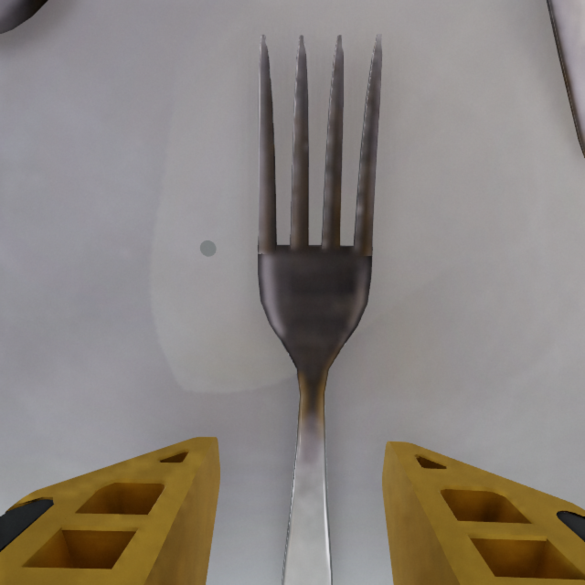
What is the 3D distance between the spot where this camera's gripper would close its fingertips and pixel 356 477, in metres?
0.03

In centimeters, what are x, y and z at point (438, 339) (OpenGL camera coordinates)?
(3.7, -1.2, -9.9)

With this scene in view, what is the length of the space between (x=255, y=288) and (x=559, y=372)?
0.08 m

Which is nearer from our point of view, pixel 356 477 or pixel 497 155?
pixel 497 155

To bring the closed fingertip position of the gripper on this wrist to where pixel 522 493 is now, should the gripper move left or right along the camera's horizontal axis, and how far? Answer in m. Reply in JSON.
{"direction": "right", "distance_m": 0.036}

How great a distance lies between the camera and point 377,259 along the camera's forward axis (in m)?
0.09

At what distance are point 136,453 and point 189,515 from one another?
0.185ft

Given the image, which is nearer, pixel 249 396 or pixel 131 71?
pixel 131 71

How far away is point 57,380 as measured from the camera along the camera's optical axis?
4.22 inches

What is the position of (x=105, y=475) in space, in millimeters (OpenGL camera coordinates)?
(-32, -32, -68)

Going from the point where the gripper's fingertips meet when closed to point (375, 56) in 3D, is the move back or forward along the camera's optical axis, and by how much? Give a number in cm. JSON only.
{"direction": "back", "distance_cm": 1.8}

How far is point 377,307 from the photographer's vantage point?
9.7 centimetres

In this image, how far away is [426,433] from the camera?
4.19 inches

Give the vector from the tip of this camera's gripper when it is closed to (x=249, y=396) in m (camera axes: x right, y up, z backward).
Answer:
(-0.014, 0.009, -0.016)

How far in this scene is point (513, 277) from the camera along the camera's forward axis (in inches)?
3.70

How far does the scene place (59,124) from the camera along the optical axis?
8.9cm

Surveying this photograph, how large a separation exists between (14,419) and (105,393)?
0.03 meters

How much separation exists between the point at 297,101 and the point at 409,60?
0.03 m

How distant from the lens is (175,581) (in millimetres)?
57

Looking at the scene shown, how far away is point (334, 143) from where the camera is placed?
0.267 feet

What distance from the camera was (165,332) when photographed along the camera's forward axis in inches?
4.01

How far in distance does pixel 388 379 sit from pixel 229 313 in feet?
0.15

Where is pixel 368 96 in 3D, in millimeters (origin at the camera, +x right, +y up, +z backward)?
(15, 38, -76)

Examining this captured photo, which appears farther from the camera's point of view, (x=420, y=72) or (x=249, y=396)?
(x=249, y=396)
